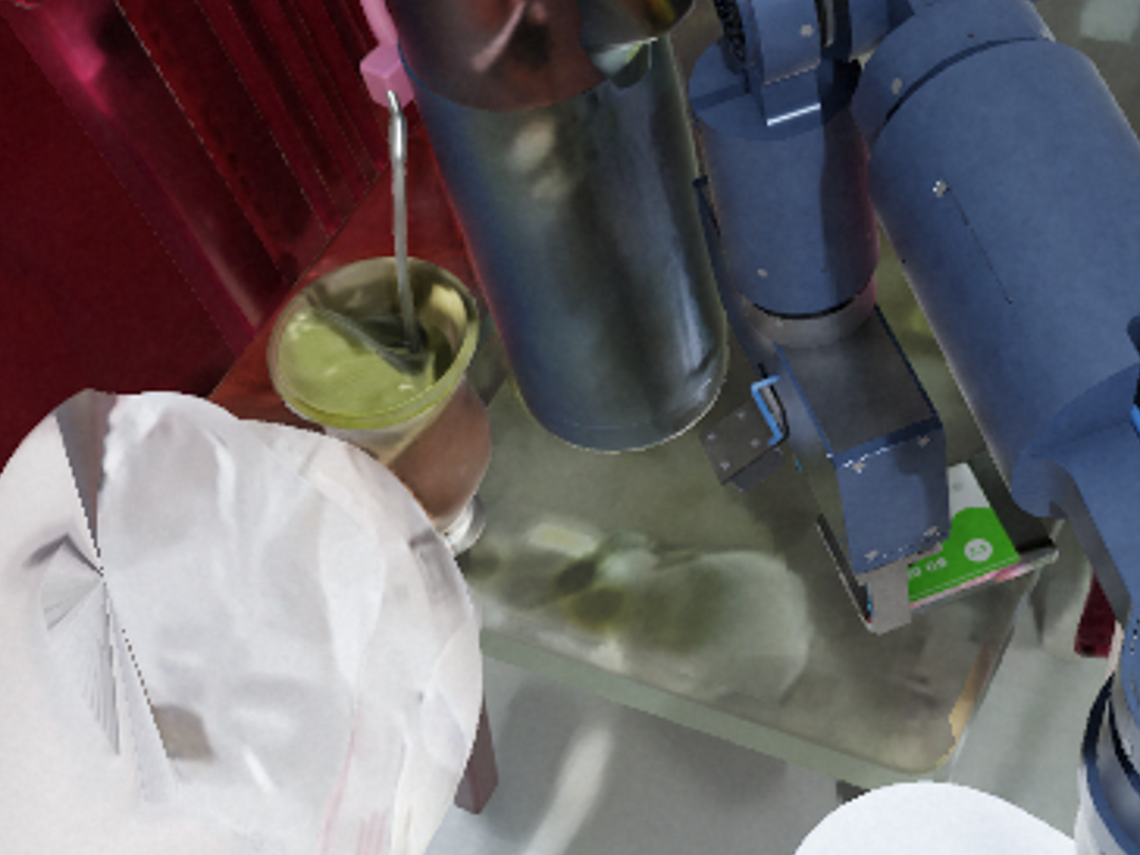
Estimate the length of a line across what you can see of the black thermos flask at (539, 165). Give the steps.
Real span ≈ 11.2 cm
Opposite edges: (454, 208), (682, 94)
Apparent span = √((682 − 454)² + (208 − 94)²) = 255 px
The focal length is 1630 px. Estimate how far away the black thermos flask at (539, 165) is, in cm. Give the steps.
Distance = focal length × real span / apparent span = 1630 × 11.2 / 255 = 71.6 cm
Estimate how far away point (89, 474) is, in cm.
53.0
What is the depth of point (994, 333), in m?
0.411
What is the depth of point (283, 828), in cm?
49.6
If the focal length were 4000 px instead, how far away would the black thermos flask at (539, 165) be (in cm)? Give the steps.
Distance = focal length × real span / apparent span = 4000 × 11.2 / 255 = 175.7 cm
